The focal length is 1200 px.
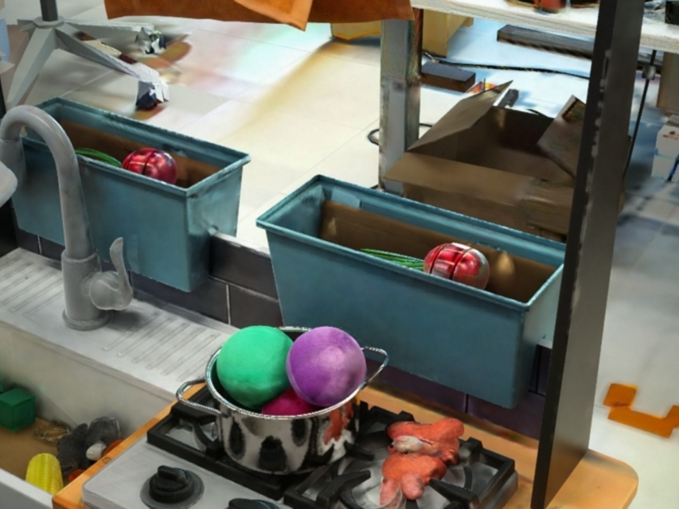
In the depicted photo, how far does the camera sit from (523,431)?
41.09 inches

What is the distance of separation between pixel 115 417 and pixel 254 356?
0.910 feet

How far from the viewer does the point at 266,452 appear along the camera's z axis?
93.4 centimetres

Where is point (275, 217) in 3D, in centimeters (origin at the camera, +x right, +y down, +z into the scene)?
(-5.6, -3.3, 105.9)

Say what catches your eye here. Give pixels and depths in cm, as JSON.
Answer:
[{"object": "green ball", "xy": [252, 374], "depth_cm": 94.9}, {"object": "orange-red plush toy", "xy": [420, 441], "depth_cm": 96.0}, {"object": "silver pot", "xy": [324, 439], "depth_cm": 93.6}, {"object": "purple ball", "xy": [322, 350], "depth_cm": 92.8}, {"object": "tap", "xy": [55, 141], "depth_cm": 110.8}, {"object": "gray faucet", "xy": [84, 313], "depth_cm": 118.5}]

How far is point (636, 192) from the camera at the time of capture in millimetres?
2707

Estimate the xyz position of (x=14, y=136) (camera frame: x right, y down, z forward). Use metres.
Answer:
(-0.312, -0.113, 1.154)

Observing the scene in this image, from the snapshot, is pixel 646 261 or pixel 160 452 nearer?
pixel 160 452

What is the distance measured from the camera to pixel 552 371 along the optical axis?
0.901m

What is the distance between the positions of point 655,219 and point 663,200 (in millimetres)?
94

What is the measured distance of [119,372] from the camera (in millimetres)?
1135

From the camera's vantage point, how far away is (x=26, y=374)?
4.018 ft

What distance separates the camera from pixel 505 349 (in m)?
0.964

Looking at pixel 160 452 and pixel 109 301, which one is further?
pixel 109 301

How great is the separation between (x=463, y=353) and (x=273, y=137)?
2.027 metres

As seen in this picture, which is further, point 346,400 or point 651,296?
point 651,296

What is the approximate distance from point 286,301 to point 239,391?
0.148 m

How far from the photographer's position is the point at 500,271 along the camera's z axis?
3.368 ft
